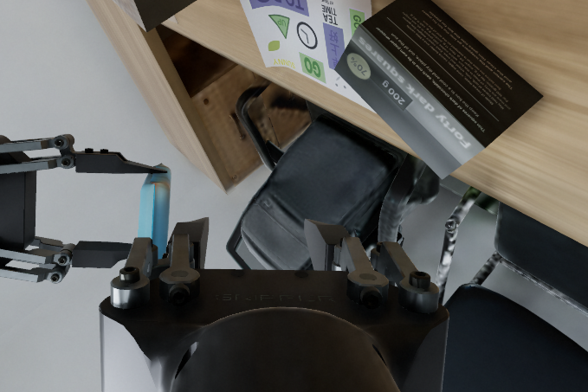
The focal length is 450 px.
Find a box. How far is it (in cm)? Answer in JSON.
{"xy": [453, 99], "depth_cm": 32.6}
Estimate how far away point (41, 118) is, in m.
1.57
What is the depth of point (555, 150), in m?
0.36
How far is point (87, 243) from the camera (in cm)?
31.9
